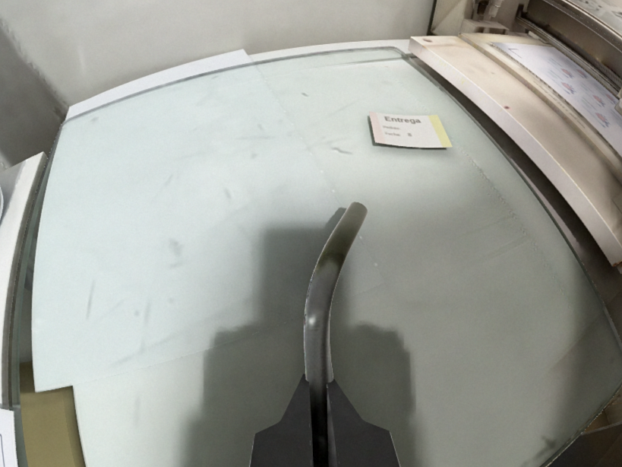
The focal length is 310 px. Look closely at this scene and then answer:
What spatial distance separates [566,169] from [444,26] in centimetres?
27.1

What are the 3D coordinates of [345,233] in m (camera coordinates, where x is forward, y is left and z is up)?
(0.114, -0.013, 0.000)

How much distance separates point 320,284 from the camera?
0.10 metres

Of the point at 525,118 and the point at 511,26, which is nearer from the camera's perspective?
the point at 525,118

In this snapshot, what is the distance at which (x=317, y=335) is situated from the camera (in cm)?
9.2

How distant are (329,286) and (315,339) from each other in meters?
0.02

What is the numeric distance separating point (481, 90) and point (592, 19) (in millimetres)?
240

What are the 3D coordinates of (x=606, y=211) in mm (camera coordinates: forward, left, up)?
(146, -201, 13)

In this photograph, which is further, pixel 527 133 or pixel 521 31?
pixel 521 31

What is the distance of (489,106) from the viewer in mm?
210

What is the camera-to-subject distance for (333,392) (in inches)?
3.10

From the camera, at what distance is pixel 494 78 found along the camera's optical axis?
0.22 m

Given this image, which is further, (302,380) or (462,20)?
(462,20)

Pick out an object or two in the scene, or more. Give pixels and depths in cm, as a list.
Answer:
- delivery slip (418, 131): 21.7 cm

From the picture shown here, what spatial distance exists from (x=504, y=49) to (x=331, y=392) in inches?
14.10

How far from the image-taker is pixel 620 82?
8.46 inches

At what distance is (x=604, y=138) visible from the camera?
7.17 inches

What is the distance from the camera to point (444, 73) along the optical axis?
241mm
